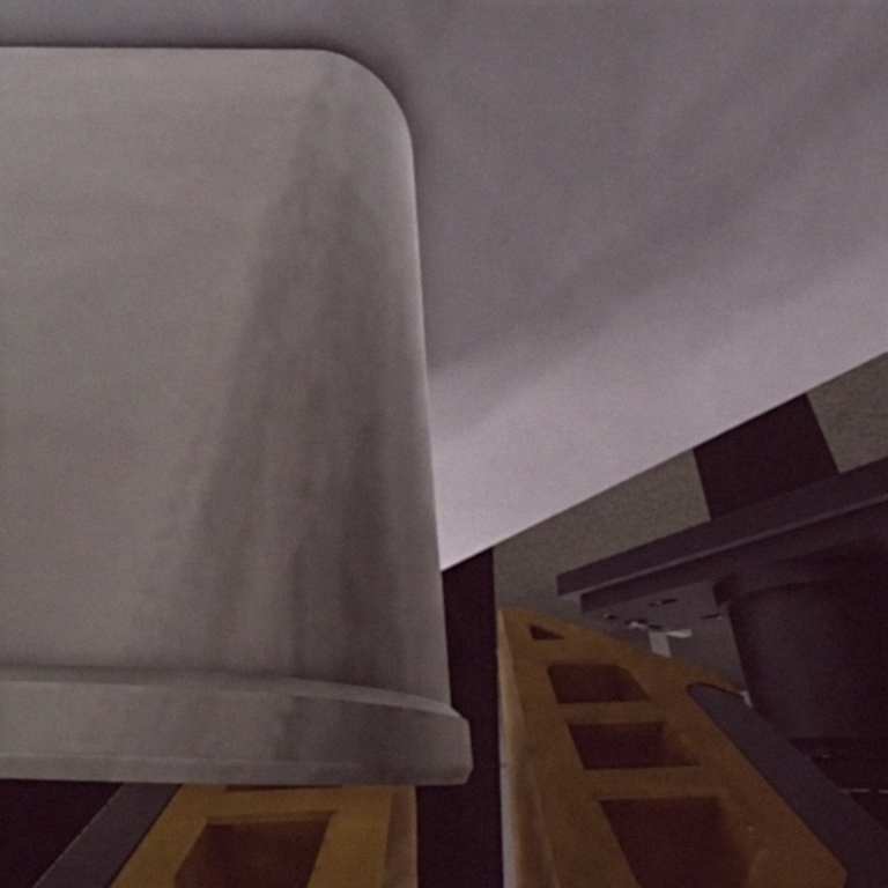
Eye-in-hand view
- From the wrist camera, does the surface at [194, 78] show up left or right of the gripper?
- Left.
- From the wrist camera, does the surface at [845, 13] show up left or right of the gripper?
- Right.
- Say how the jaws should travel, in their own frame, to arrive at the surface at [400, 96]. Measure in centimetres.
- 0.8 centimeters to the left, 8.3 centimeters up, 3.3 centimeters forward.
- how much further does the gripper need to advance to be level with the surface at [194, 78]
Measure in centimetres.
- 1.7 centimeters.
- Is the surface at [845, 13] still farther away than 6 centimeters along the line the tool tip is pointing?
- Nope.
